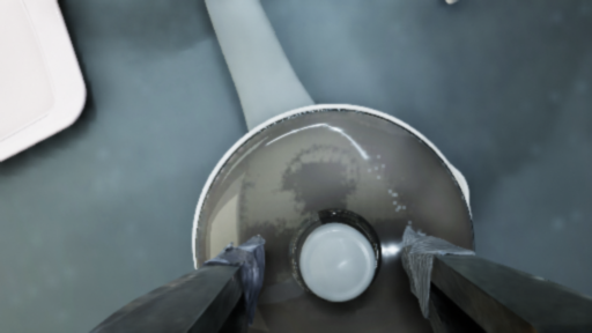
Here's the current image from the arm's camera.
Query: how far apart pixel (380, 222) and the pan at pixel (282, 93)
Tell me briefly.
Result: Looks like 0.067m.
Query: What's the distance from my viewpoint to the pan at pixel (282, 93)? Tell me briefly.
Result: 0.167m.
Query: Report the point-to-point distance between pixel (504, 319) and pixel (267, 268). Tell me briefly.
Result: 0.091m or so.
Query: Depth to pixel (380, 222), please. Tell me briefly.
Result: The depth is 0.152m.
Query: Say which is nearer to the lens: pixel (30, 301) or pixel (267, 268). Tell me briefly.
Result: It's pixel (267, 268).
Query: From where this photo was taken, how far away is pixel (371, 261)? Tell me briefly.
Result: Approximately 0.137m.
